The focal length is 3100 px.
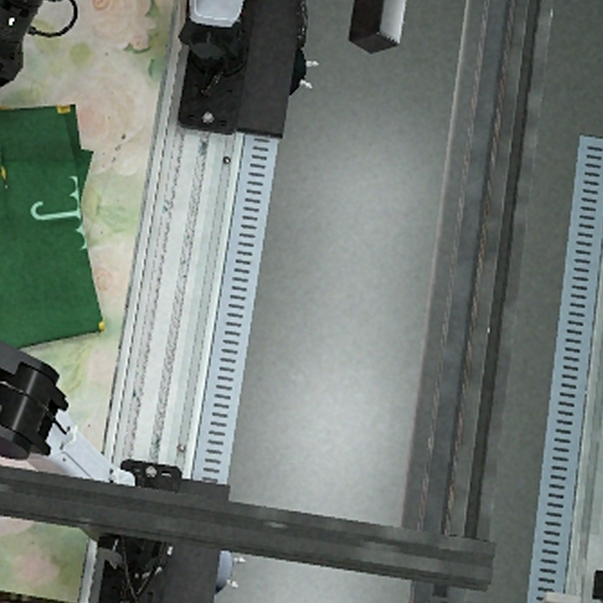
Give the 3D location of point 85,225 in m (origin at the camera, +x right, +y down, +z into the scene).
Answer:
(-0.248, -0.087, 3.565)

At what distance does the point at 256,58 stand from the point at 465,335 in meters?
1.195

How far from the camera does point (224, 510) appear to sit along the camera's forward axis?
2.237 m

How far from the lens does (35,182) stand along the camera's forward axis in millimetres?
3564

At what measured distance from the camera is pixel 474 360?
7.525 feet

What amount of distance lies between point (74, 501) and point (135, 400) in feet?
4.142

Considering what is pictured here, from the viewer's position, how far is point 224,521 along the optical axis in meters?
2.243

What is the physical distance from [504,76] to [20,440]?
2.845 feet

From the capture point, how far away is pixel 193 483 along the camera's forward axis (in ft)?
11.318

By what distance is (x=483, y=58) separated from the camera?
2577mm

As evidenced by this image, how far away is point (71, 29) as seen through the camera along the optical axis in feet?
11.978

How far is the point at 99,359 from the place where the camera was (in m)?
3.509

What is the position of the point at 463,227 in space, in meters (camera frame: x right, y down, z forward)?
(0.131, -0.060, 2.521)

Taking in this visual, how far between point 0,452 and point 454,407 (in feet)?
2.517

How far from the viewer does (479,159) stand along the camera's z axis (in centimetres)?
254.4

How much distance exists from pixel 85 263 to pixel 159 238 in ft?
0.316

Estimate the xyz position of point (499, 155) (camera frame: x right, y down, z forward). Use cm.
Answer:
(15.0, -11.0, 235.4)
